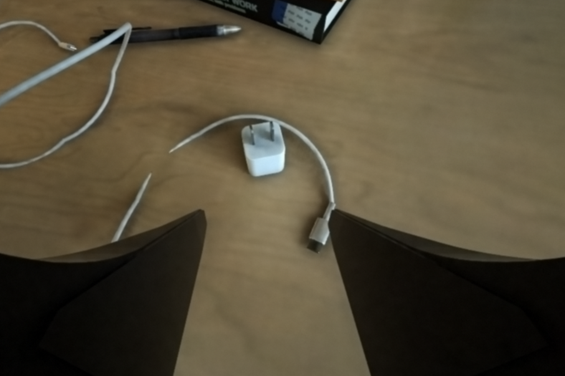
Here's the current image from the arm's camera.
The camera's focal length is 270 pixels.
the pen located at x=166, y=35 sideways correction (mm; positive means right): -90
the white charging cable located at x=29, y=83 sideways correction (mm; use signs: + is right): -100
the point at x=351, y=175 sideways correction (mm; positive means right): 61
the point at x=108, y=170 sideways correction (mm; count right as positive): -118
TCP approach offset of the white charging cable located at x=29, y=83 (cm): 2.7
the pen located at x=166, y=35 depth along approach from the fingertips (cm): 19.2
